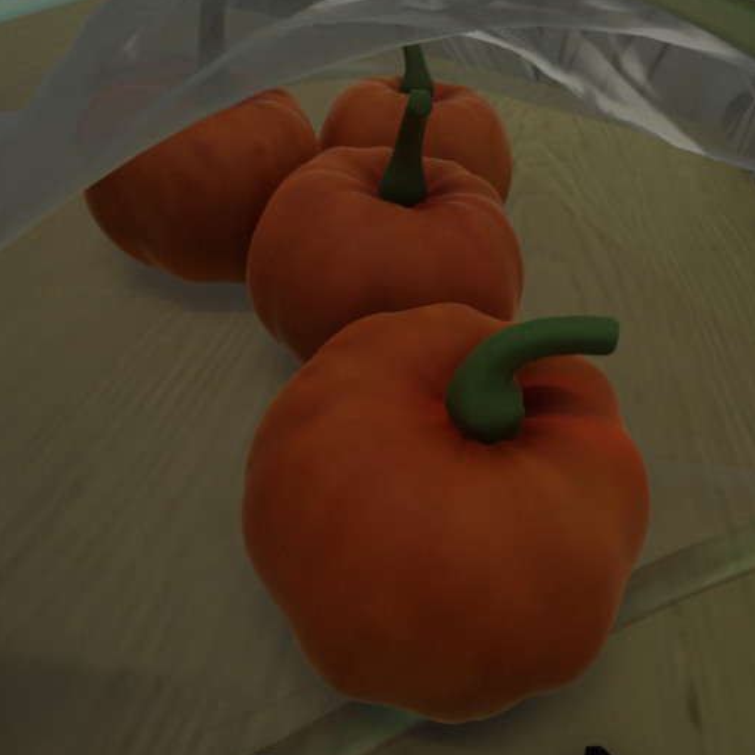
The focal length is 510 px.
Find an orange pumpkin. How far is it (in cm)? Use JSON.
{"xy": [478, 596], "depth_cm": 7.1}
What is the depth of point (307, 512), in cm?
7.9
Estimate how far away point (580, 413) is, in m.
0.093
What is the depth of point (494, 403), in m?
0.085
